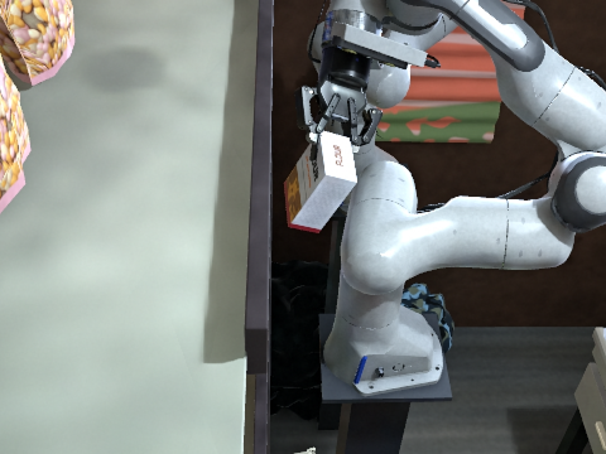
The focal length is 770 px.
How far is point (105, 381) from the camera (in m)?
0.377
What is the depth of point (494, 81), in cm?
204.3
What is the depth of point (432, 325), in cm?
152.4
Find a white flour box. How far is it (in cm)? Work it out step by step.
Location: (320, 182)
Endpoints: (291, 226), (349, 139)
Size in the image = √((349 - 291)² + (226 - 139)²) = 105 px
Physical size ≈ 15.9 cm
Distance from the camera = focal length · physical size / size in the image = 770 · 15.9 / 105 = 116.6 cm
